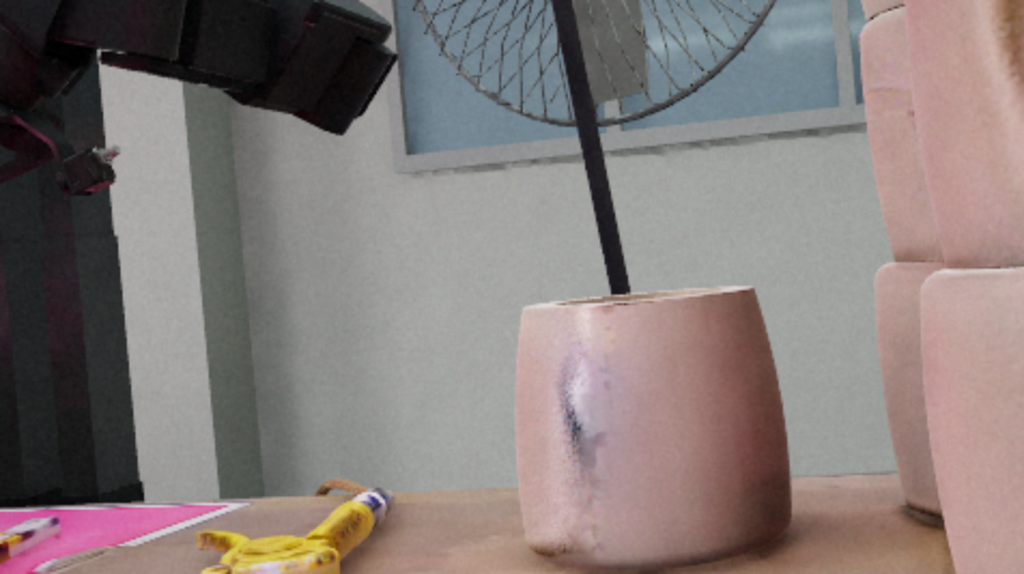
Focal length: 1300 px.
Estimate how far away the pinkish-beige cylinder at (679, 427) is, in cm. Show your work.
Physical span ~ 13.5 cm
Edge pixels: (516, 442), (784, 419)
Apparent span = sqrt((784 - 516)**2 + (442 - 419)**2) = 269 px
Depth = focal length * physical span / apparent span = 1300 * 13.5 / 269 = 65.2 cm
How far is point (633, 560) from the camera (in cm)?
61.4
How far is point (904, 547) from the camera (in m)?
0.626
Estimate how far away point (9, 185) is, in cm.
147.4
